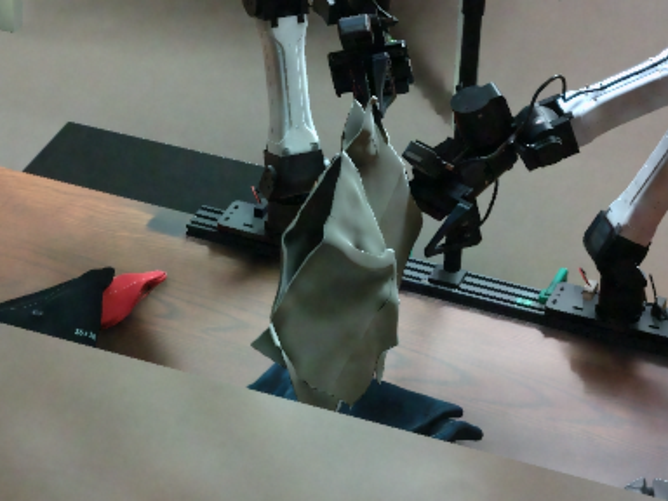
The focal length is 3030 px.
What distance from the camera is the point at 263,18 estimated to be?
4.200 meters

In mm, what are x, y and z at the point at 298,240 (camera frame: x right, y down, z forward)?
(-44, -12, 3723)

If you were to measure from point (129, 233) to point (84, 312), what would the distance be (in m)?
0.269

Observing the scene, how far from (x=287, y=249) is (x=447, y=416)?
1.341 ft

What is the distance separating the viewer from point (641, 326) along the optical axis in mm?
4187

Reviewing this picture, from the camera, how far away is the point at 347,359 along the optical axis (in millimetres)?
3705

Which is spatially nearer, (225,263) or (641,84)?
(641,84)

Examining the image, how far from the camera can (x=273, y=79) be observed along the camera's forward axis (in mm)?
4238

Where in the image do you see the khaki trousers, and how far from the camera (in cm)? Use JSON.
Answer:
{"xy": [340, 357], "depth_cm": 369.5}

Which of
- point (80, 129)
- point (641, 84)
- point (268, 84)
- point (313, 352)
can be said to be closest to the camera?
point (313, 352)

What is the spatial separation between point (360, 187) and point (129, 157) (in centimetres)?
148.0

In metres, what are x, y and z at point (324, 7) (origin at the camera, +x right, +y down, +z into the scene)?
(-0.013, -0.317, 3.965)

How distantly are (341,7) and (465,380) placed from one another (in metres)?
0.549

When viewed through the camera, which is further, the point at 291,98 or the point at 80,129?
the point at 80,129

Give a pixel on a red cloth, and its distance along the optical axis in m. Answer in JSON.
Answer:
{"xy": [122, 286], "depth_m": 4.272}

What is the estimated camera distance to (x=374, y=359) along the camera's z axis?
3.772 metres

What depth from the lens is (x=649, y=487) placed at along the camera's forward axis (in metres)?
3.930

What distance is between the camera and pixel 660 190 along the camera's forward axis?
13.427 ft

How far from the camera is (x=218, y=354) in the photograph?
13.655ft
